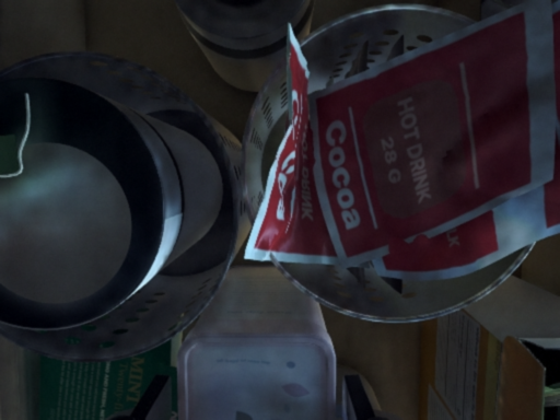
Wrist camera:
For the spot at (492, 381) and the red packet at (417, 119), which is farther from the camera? the spot at (492, 381)
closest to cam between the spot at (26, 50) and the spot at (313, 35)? the spot at (313, 35)
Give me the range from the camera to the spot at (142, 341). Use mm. 173 mm
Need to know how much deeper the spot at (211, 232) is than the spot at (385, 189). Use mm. 128 mm
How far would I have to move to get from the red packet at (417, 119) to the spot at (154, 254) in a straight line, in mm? 108 mm
